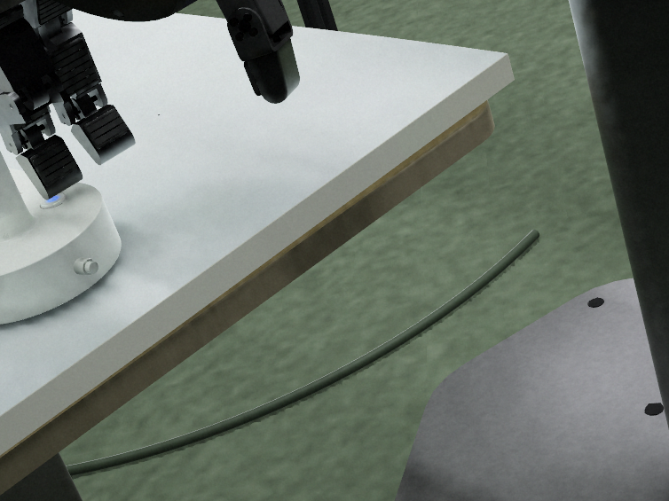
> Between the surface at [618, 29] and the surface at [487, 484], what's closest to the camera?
The surface at [618, 29]
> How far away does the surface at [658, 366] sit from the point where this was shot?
74.8 centimeters
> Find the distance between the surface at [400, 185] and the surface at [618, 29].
19.7 centimeters
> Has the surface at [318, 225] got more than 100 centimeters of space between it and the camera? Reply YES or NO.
NO
